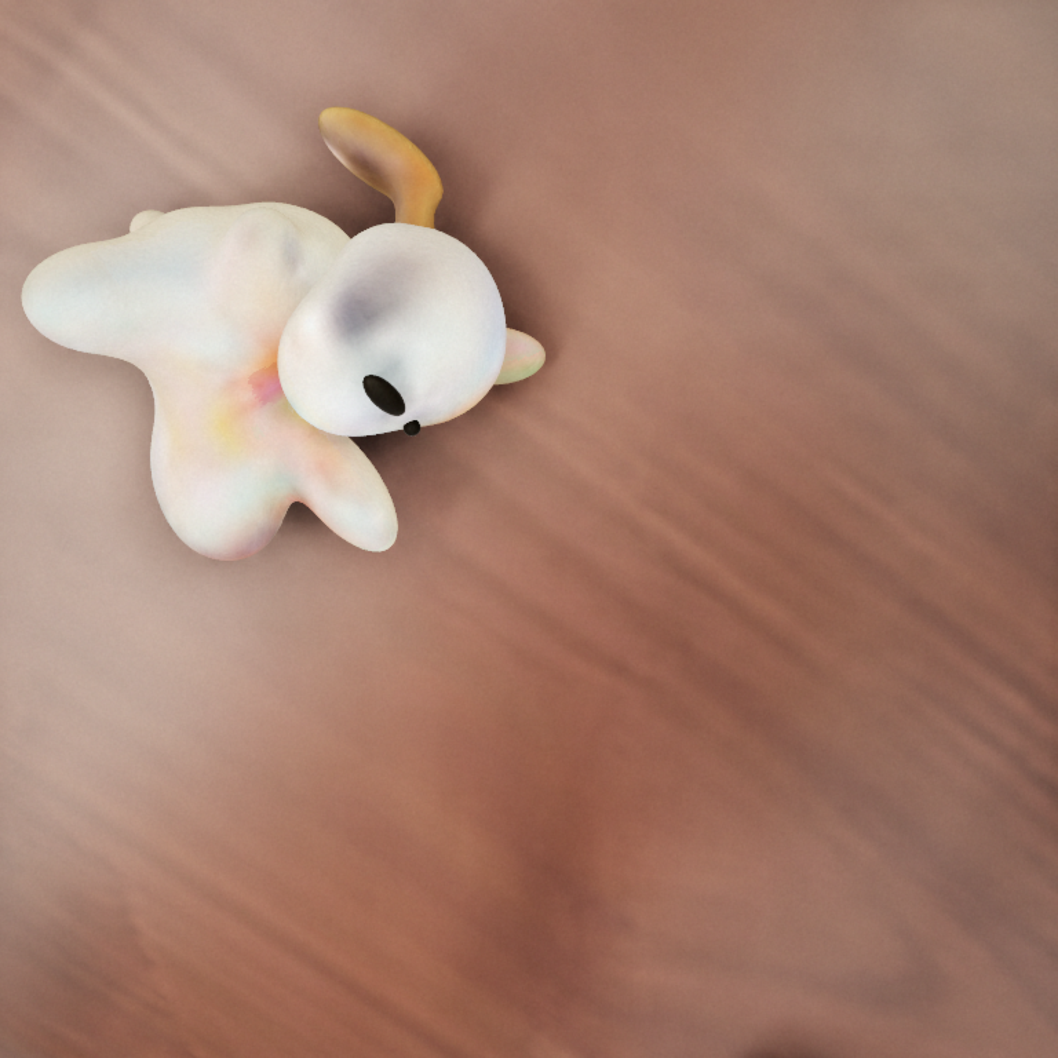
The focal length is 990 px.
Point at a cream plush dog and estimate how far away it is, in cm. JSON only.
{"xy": [310, 334], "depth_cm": 13.2}
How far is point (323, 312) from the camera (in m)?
0.132
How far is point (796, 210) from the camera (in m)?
0.159
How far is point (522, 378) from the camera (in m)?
0.160
